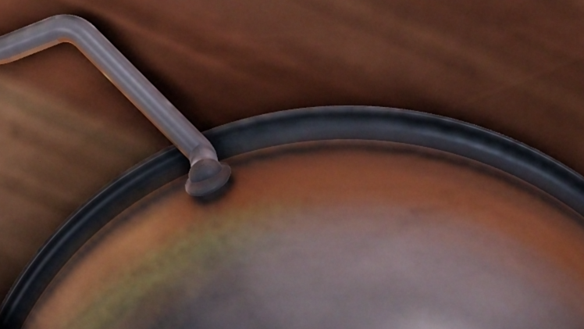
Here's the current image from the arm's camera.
Prompt: Find the depth of the spot at pixel (x=110, y=125). I need it in m. Format: JSON
Response: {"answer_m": 0.112}

Prompt: Find the depth of the spot at pixel (x=418, y=33). I need it in m. Format: JSON
Response: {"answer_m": 0.108}

Prompt: Find the depth of the spot at pixel (x=529, y=106). I need it in m. Format: JSON
Response: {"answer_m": 0.109}

Prompt: Find the depth of the spot at pixel (x=412, y=280). I need it in m. Format: JSON
Response: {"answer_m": 0.088}

Prompt: Find the depth of the spot at pixel (x=128, y=194). I need it in m. Format: JSON
Response: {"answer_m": 0.110}

Prompt: Find the depth of the spot at pixel (x=468, y=44). I need it in m. Format: JSON
Response: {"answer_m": 0.108}

